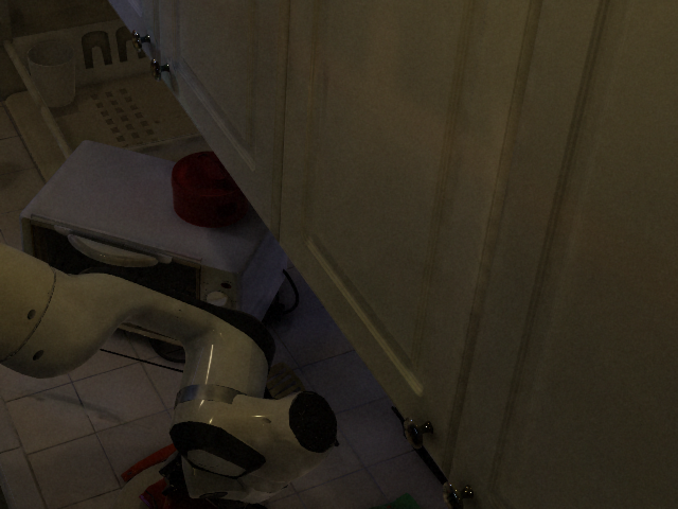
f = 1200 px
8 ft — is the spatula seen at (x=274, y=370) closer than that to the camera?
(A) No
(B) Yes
B

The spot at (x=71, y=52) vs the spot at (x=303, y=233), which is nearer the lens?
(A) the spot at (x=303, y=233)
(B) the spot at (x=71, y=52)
A

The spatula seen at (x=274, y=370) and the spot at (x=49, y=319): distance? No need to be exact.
2 ft

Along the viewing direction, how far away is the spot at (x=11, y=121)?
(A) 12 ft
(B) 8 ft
B

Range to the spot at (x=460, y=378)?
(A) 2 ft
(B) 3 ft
B

